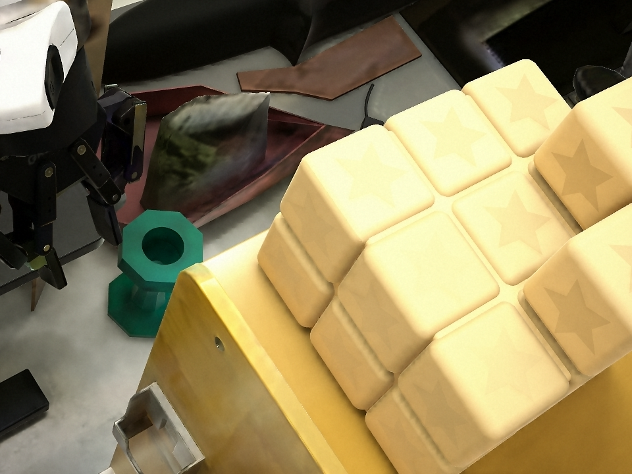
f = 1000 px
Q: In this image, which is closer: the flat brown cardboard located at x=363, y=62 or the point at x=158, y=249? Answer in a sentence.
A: The point at x=158, y=249 is closer to the camera.
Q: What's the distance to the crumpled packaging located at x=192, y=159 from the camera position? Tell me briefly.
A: Around 1.65m.
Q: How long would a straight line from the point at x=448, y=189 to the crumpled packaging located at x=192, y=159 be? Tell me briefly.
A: Close to 1.14m.
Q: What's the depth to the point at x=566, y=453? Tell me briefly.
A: Approximately 0.62m.
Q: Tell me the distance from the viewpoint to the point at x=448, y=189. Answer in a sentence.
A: The depth is 0.54m.
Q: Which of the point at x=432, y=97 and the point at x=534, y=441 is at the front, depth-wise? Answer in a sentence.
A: It's the point at x=534, y=441.
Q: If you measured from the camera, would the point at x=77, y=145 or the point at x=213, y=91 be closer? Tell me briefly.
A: Going with the point at x=77, y=145.
